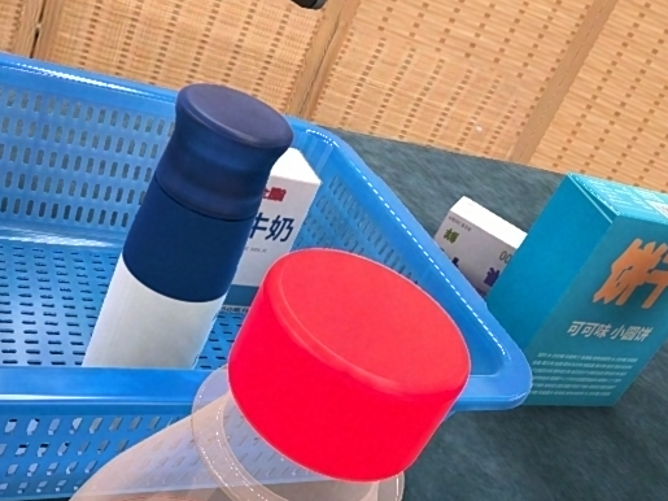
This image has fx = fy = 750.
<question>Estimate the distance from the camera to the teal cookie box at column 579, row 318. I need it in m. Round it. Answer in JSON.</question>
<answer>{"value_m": 0.51}</answer>
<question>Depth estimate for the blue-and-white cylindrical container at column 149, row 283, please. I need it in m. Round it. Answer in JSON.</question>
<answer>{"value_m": 0.30}</answer>
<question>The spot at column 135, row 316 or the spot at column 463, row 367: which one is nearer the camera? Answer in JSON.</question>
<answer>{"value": "spot at column 463, row 367"}</answer>
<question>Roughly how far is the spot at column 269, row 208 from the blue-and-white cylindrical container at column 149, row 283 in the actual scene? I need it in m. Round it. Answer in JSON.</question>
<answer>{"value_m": 0.15}</answer>
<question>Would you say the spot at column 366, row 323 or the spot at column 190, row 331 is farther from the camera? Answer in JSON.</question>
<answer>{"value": "spot at column 190, row 331"}</answer>
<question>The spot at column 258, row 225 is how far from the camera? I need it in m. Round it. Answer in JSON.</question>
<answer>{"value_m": 0.44}</answer>
